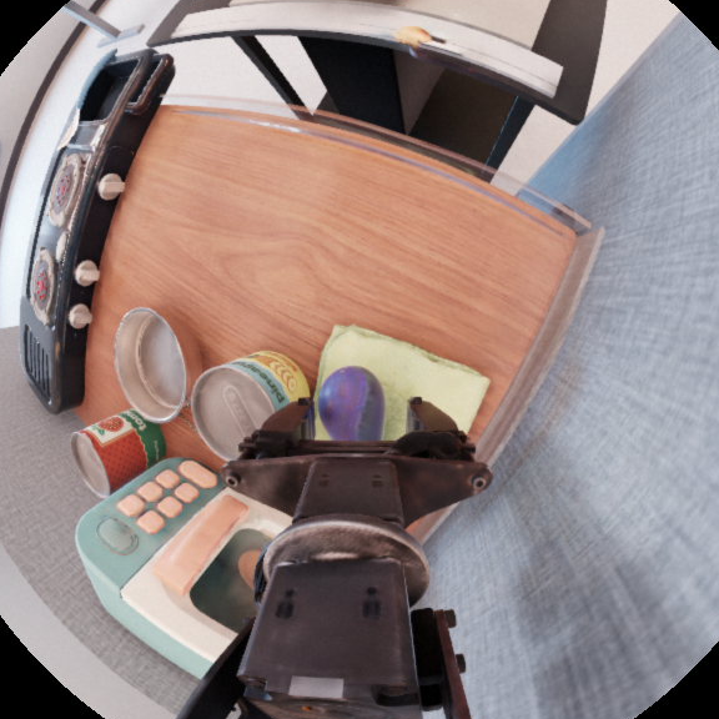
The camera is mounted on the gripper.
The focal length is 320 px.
What's the camera depth reading for the spot at pixel (514, 519)?
13.6 centimetres
What's the camera's distance to the black toy stove seen at (73, 172)?
18.9 centimetres
Work out how far the purple egg-shaped toy seen at (358, 391) is from the camera's viewpoint.
16.9 centimetres
Which is closer: the spot at pixel (614, 543), the saucepan seen at (164, 347)?
The spot at pixel (614, 543)
How far is the spot at pixel (689, 265) from me, looking through this camera?
7.1 centimetres
In this picture, how far from the camera is the spot at pixel (321, 365)?
21.3 centimetres
Which has the larger depth value, the spot at pixel (507, 162) or the spot at pixel (196, 635)?
The spot at pixel (507, 162)
